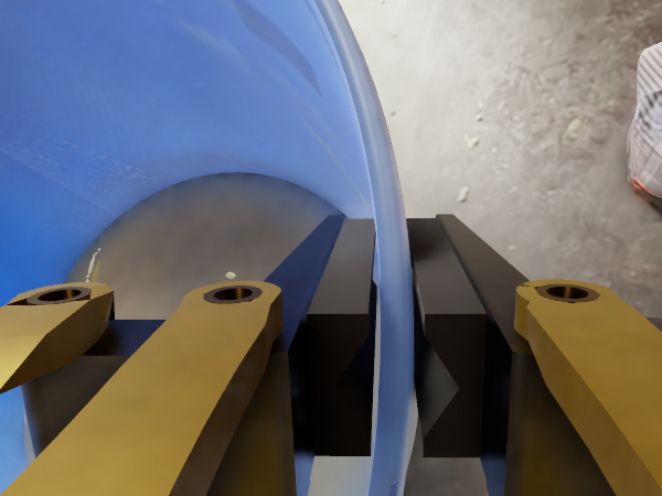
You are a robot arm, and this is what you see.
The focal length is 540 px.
Checking: how far is the surface at (448, 186) from my camera right now in millimetres?
333 millimeters
Camera distance of the surface at (180, 201) in millimetres?
314 millimeters
camera to the surface at (531, 186) distance pls
In millimetres, please.
315 millimeters
Of the surface at (361, 348) and the surface at (547, 74), which is a longer way from the camera?
the surface at (547, 74)
How far away does the surface at (620, 77) sit from the point where this was shot in millimetres?
309 millimeters
Estimate, in the real 3D scene, the distance from the surface at (620, 77) to the surface at (180, 201). In millimetres, please.
267 millimeters
